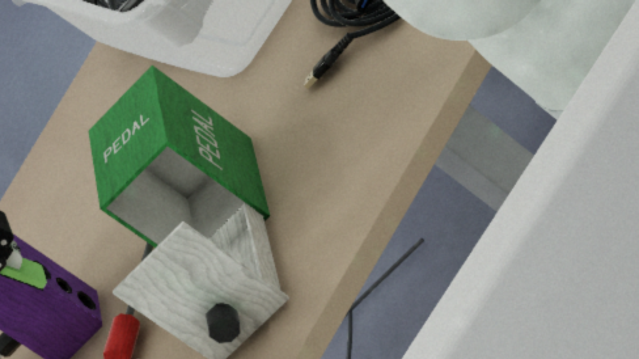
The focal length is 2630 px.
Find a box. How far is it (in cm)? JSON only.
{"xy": [214, 291], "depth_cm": 181.8}
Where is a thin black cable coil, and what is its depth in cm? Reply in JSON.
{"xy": [384, 15], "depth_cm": 192.4}
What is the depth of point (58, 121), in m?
2.31
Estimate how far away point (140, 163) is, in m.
1.89
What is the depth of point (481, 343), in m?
0.99
